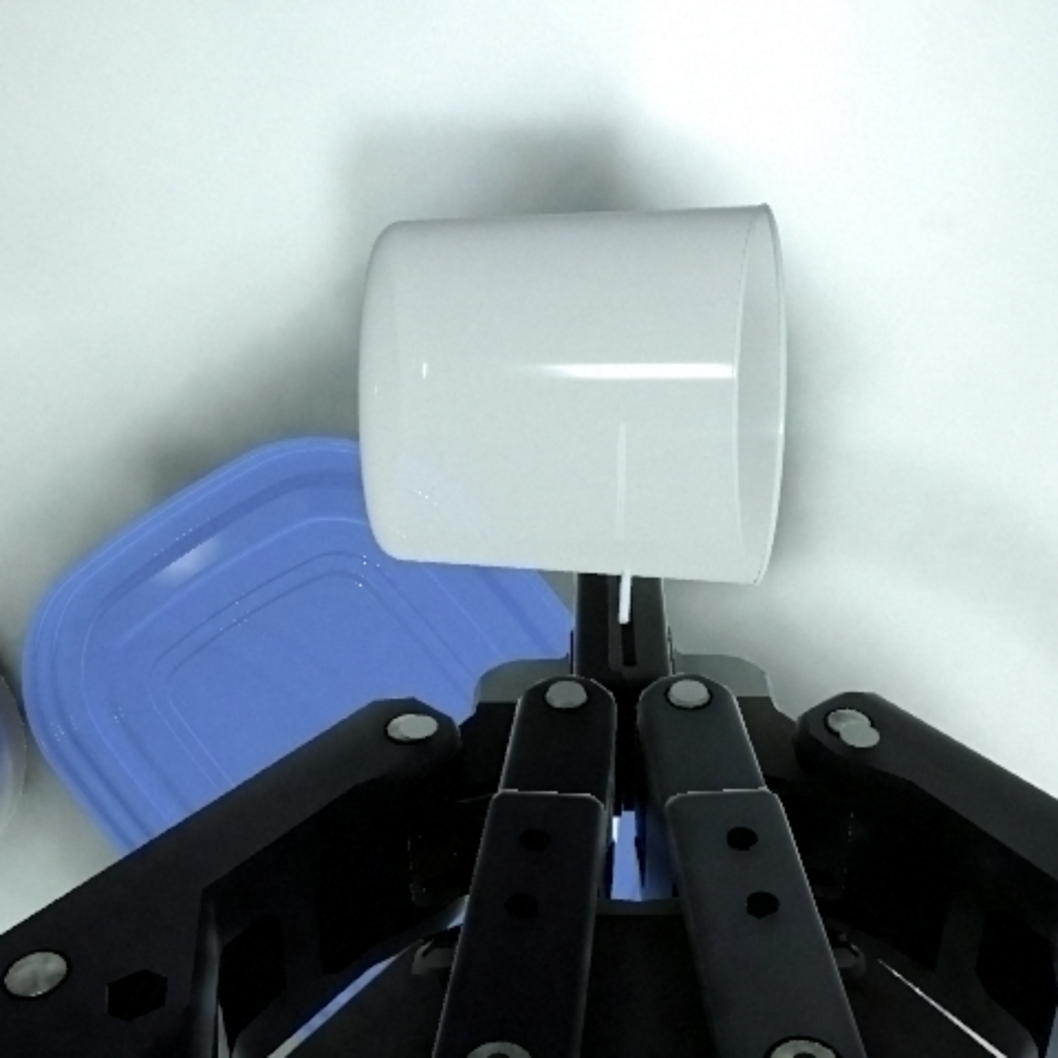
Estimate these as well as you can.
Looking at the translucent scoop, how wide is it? 4.8 cm.
